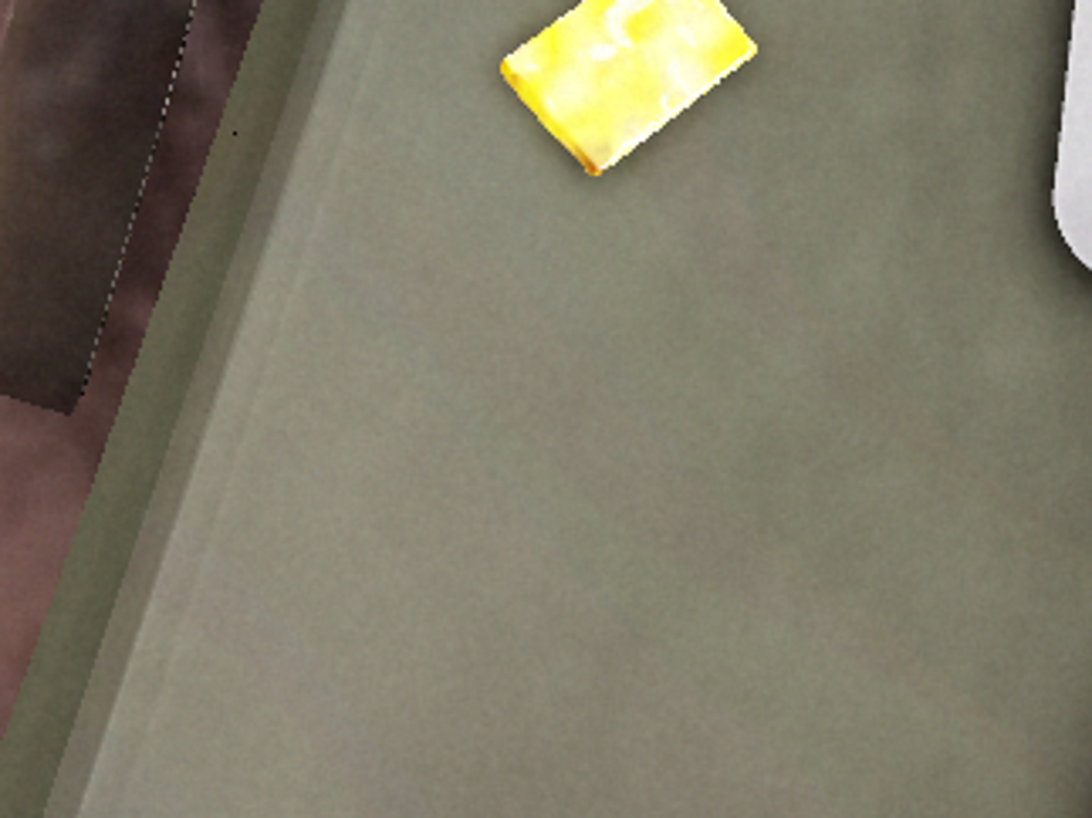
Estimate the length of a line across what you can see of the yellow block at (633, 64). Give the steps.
True size ≈ 4.5 cm
Endpoints: (585, 3), (672, 115)
Size in the image = sqrt((672 - 585)^2 + (115 - 3)^2) = 142 px
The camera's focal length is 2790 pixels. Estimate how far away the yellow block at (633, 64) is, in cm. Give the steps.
Distance from the camera = focal length * true size / size in the image = 2790 * 4.5 / 142 = 88.4 cm
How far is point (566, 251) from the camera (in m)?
0.862
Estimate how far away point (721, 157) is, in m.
0.898
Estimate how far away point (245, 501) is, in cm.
79.0
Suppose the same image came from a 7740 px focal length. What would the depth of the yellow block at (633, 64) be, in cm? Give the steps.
Distance from the camera = focal length * true size / size in the image = 7740 * 4.5 / 142 = 245.3 cm
